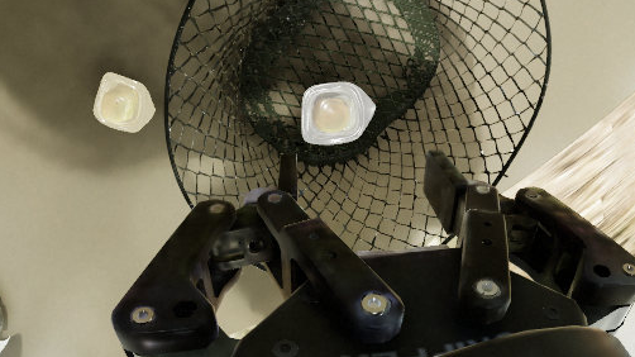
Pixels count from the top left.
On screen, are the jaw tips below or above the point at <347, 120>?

In the photo, the jaw tips are below the point at <347, 120>.

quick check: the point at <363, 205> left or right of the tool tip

I'm going with right.

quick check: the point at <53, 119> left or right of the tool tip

I'm going with left.

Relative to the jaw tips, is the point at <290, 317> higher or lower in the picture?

The point at <290, 317> is lower in the picture.

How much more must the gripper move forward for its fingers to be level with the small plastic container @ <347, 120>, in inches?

That'd be 2.8 in.

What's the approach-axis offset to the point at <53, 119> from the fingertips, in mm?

Roughly 103 mm ahead of the tips.

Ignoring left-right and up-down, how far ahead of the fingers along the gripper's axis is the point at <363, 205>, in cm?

About 10.3 cm.

